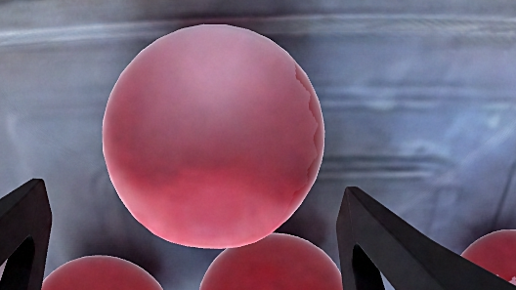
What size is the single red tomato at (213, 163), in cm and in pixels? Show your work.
True span ≈ 5.4 cm
Endpoints: (213, 24), (213, 247)
Span in pixels = 247 − 24 = 223 px
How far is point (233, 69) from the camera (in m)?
0.104
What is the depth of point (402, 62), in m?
0.144
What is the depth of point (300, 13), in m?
0.120
